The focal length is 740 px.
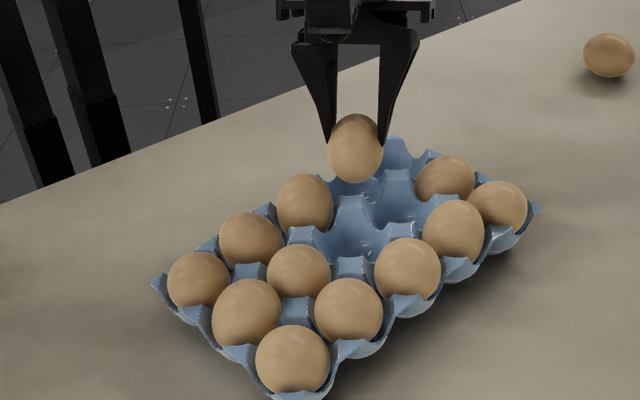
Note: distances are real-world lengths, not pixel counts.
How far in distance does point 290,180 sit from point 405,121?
0.641 ft

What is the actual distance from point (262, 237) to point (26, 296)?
0.18m

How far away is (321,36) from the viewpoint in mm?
430

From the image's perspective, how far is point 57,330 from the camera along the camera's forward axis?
0.50m

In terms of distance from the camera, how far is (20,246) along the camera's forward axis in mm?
574

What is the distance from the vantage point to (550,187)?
0.59 metres

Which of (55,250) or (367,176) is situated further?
(55,250)

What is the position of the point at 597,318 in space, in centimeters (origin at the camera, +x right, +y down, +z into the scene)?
(17.7, 7.6, 47.4)

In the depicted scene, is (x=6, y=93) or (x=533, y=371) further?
(x=6, y=93)

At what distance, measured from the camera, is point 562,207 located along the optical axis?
565 millimetres

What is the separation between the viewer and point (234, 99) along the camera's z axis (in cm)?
232.3

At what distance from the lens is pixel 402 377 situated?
0.45 meters

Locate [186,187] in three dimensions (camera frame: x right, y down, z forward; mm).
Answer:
(-112, -11, 621)

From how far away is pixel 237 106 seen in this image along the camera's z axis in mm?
2289

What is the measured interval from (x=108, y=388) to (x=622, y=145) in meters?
0.45

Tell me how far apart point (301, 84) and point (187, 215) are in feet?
5.98

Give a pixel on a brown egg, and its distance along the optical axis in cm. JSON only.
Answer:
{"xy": [297, 352], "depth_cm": 40.4}

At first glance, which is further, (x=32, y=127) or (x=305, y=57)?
(x=32, y=127)
